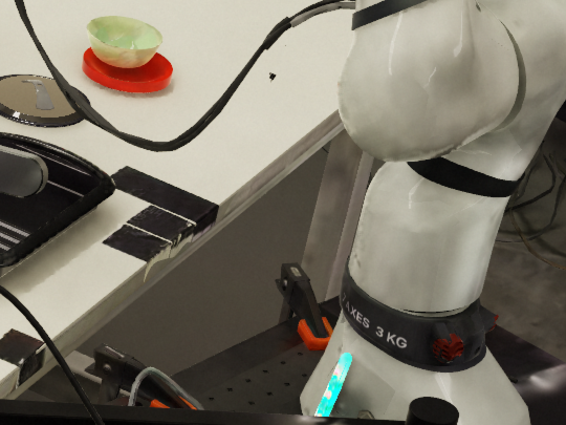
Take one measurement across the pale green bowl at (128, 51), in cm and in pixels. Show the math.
True span ≈ 8.1 cm
Opposite edges: (89, 41), (162, 41)
Apparent span = 162 - 89 = 73 px
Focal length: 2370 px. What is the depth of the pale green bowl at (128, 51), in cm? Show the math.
Depth = focal length · true span / apparent span = 2370 · 8.1 / 73 = 263.0 cm
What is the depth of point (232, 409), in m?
2.083
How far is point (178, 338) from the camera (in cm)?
361.2
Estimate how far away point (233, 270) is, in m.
3.819
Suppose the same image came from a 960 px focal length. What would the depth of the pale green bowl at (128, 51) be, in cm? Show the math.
Depth = focal length · true span / apparent span = 960 · 8.1 / 73 = 106.5 cm
